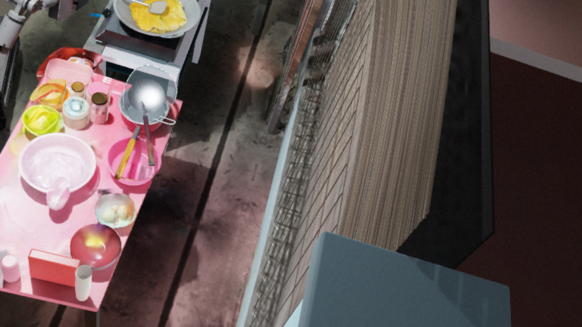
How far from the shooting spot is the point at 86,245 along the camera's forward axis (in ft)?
7.373

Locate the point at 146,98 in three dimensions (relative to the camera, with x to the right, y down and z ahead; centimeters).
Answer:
(-62.1, -27.9, 263.2)

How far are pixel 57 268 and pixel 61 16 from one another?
1.081 metres

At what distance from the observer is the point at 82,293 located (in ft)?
6.875

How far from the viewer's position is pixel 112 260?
2210 millimetres

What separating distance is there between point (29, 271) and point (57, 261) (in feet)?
0.472

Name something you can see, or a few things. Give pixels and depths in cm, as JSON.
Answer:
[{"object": "red box", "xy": [39, 259], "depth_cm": 203.7}, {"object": "pink shaker", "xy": [10, 276], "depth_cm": 208.9}, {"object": "skimmer", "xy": [144, 93], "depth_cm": 263.4}, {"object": "metal spatula", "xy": [161, 7], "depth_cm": 276.8}]

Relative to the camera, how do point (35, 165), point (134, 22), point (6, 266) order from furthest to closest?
point (134, 22) > point (35, 165) > point (6, 266)

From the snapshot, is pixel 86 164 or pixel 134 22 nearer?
pixel 86 164

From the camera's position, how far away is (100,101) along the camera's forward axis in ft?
8.192

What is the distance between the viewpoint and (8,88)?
3.023 meters

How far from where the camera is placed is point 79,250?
2.216m

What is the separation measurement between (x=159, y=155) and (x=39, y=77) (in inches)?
26.82

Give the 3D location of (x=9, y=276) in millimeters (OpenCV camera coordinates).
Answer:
(-960, 386, 2088)

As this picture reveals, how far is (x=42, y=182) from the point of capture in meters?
2.332

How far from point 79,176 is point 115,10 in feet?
2.587

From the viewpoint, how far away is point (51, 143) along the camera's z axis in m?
2.441

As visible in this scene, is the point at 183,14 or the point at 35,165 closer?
the point at 35,165
